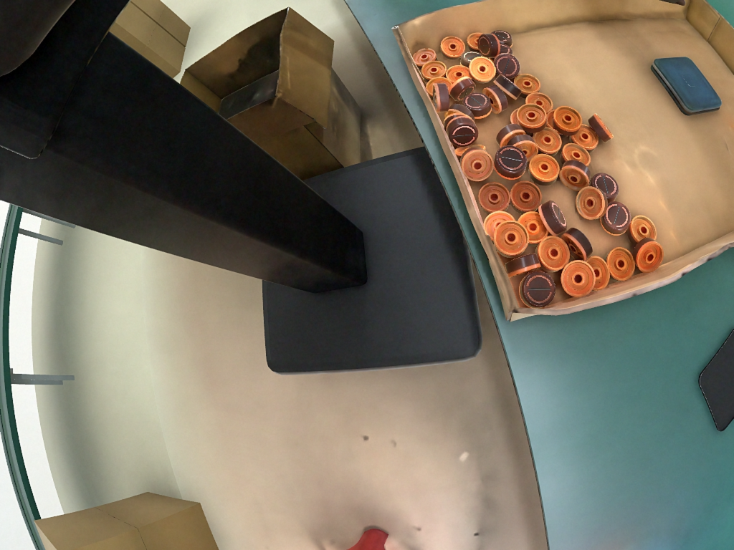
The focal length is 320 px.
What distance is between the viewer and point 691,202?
0.181 m

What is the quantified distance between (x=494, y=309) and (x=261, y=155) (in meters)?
0.375

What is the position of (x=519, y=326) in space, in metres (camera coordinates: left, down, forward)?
(-0.120, 0.041, 0.232)

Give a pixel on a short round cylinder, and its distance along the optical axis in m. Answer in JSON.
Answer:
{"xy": [528, 195], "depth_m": 0.233}

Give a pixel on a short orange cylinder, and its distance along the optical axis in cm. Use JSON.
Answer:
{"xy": [563, 122], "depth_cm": 22.1}

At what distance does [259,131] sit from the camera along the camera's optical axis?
730 mm

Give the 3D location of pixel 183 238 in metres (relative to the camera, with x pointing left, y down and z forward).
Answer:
(0.239, -0.047, 0.370)

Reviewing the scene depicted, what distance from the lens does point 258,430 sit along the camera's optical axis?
111.1 cm

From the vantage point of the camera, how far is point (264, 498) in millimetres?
1050

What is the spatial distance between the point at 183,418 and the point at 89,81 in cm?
153.3

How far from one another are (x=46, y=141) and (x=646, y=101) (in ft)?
1.694

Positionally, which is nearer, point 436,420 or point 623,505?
point 623,505

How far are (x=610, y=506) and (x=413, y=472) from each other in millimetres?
849

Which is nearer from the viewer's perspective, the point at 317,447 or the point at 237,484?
the point at 317,447

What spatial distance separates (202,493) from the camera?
1162mm

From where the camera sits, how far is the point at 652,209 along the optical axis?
0.198 metres

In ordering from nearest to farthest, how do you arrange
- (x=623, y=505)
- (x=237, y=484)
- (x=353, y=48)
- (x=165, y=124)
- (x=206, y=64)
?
(x=623, y=505), (x=165, y=124), (x=206, y=64), (x=237, y=484), (x=353, y=48)

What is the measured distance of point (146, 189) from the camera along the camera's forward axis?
245mm

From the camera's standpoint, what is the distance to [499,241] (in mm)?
221
